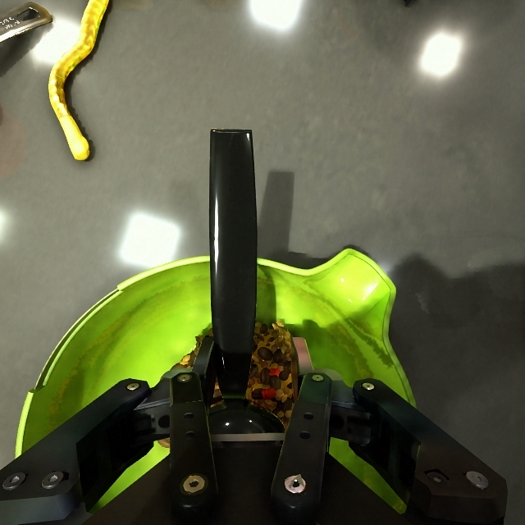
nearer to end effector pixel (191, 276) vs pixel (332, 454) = pixel (191, 276)
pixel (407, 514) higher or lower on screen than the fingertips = lower
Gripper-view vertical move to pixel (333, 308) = up
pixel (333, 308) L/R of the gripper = right
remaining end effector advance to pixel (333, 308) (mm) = 19
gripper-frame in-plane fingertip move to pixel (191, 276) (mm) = left by 36; up by 33
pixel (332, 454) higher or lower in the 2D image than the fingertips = lower
